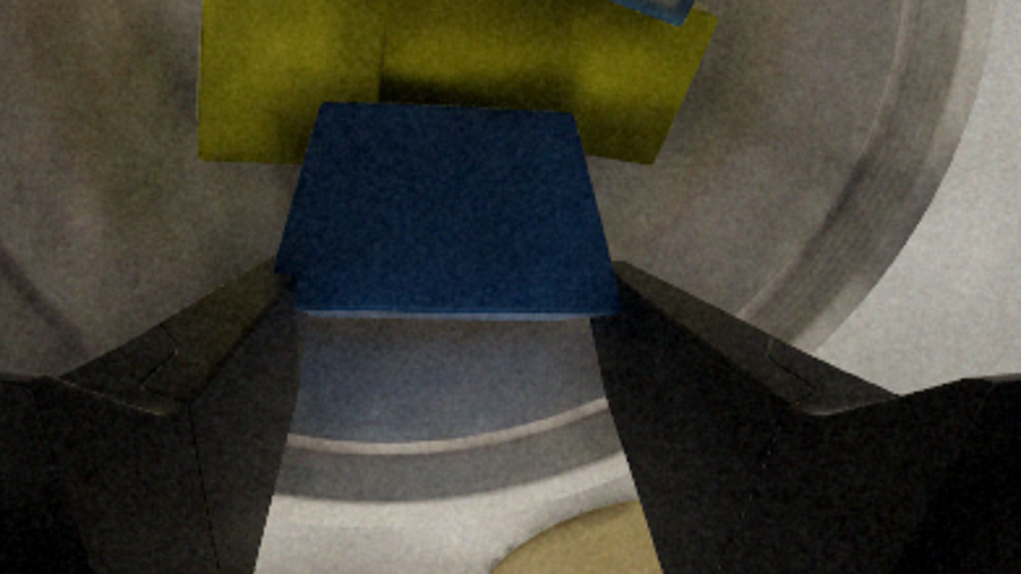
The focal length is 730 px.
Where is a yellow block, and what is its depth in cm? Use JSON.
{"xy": [254, 1], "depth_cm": 9.3}
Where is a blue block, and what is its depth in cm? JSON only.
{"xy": [372, 236], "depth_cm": 9.7}
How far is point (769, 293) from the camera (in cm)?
11.5
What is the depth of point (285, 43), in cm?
9.7
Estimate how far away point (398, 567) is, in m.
0.234
